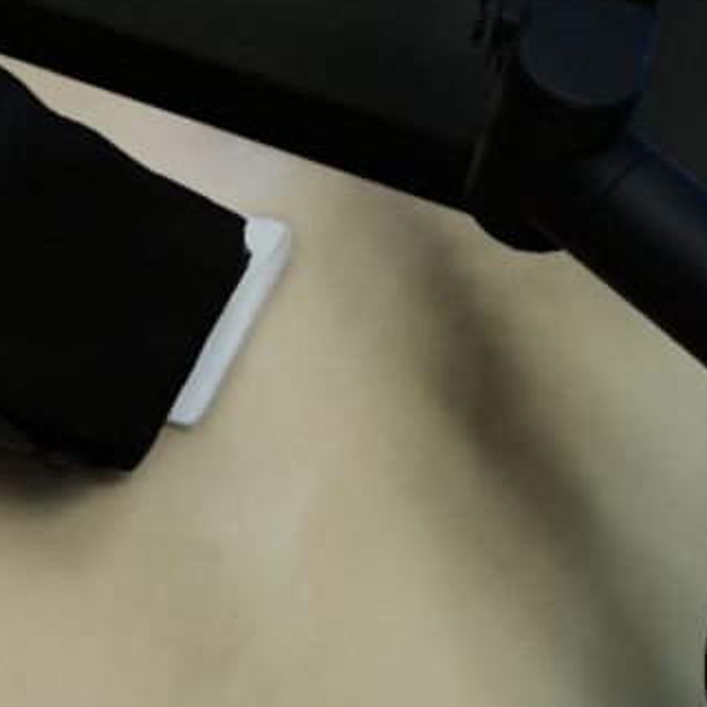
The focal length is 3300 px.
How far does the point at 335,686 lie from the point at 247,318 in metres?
0.23

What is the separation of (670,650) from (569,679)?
0.06 meters

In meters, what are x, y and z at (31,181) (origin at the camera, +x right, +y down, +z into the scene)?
(-0.183, -0.098, 1.879)

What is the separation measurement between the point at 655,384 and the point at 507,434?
98mm

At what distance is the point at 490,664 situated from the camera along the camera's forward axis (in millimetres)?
1927

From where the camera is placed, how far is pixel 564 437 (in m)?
1.98

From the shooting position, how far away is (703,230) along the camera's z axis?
5.695ft

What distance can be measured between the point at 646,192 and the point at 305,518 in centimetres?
32.5

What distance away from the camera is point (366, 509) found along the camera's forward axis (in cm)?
195.0

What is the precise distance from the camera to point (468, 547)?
1.95 metres

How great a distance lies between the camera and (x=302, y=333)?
6.508 ft

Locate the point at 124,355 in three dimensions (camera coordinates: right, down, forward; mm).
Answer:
(-129, 1, 1857)

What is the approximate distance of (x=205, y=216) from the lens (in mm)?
1885

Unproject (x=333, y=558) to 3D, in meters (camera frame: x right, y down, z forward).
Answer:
(-0.012, 0.120, 1.937)

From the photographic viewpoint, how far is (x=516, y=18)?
1835 millimetres

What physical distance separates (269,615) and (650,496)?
242 millimetres

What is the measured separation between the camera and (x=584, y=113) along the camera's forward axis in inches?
68.02

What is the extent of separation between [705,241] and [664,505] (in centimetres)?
28.5
